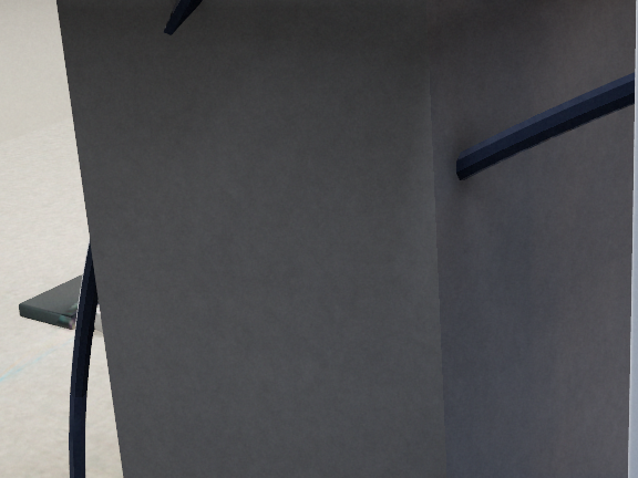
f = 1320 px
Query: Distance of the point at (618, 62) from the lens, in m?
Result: 0.445 metres or so.
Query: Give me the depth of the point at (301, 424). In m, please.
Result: 0.420 metres, roughly.
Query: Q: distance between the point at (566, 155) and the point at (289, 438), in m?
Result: They're about 0.127 metres apart.
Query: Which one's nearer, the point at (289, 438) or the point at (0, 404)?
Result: It looks like the point at (289, 438) is nearer.
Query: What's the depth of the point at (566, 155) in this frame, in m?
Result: Approximately 0.423 metres.
